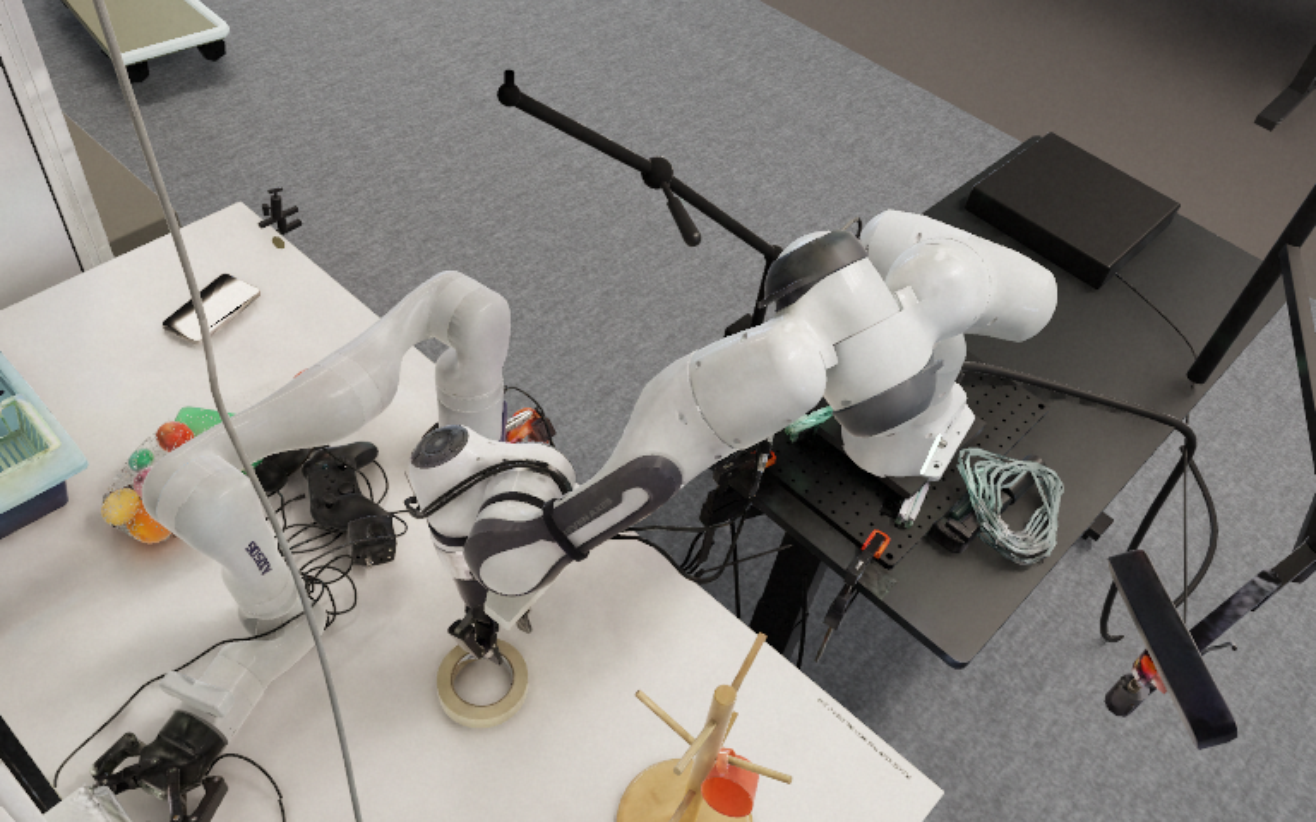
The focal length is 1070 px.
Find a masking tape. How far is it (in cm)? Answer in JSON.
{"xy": [446, 685], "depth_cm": 136.1}
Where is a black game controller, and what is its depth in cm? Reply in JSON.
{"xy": [341, 499], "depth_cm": 149.6}
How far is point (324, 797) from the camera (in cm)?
127.9
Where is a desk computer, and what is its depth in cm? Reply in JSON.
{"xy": [1090, 196], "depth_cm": 206.5}
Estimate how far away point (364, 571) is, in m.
1.49
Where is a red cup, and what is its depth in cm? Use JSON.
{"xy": [741, 788], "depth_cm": 116.8}
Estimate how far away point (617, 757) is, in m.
1.35
